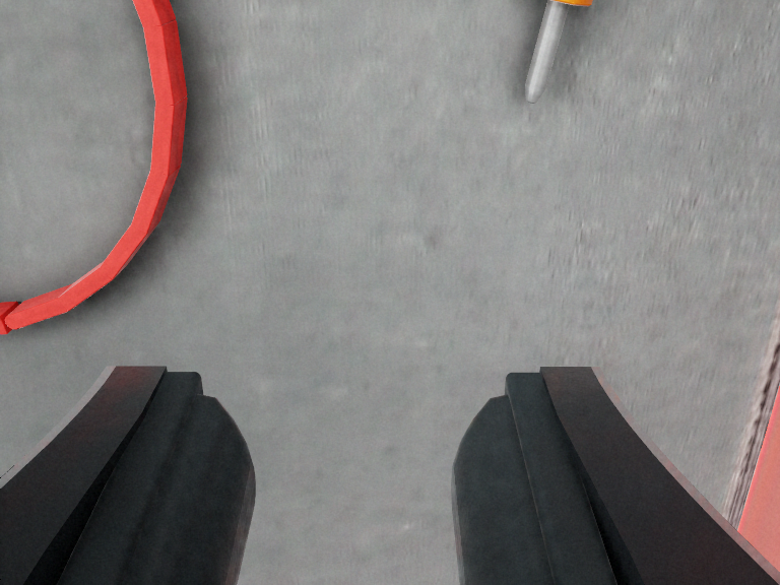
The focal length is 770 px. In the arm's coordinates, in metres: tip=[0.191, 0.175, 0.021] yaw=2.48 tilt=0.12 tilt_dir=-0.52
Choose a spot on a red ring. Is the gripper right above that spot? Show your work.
Red ring: pixel (173, 96)
Where the gripper would land: (414, 205)
Offset right in the image ≈ -0.048 m
Offset up in the image ≈ 0.025 m
Image right, in the arm's axes = (cos(yaw), sin(yaw)) = (cos(2.48), sin(2.48)) = (-0.789, 0.614)
Image up, in the arm's axes = (-sin(yaw), cos(yaw)) = (-0.614, -0.789)
Move = offset right × image right + offset up × image up = -0.048 × (-0.789, 0.614) + 0.025 × (-0.614, -0.789) = (0.023, -0.049) m
New position = tip + move = (0.191, 0.175) + (0.023, -0.049) = (0.214, 0.126) m
Length of the move = √(0.023² + (-0.049)²) = 0.054 m
Lined up (within 0.02 m)? 0.054 ≥ 0.02, so no
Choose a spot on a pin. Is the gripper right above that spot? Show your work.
Pin: pixel (534, 90)
Where the gripper would land: (414, 205)
Offset right in the image ≈ 0.023 m
Offset up in the image ≈ 0.027 m
Image right, in the arm's axes = (cos(yaw), sin(yaw)) = (cos(2.48), sin(2.48)) = (-0.789, 0.614)
Image up, in the arm's axes = (-sin(yaw), cos(yaw)) = (-0.614, -0.789)
Move = offset right × image right + offset up × image up = 0.023 × (-0.789, 0.614) + 0.027 × (-0.614, -0.789) = (-0.035, -0.007) m
New position = tip + move = (0.191, 0.175) + (-0.035, -0.007) = (0.156, 0.168) m
Length of the move = √((-0.035)² + (-0.007)²) = 0.036 m
Lined up (within 0.02 m)? 0.036 ≥ 0.02, so no
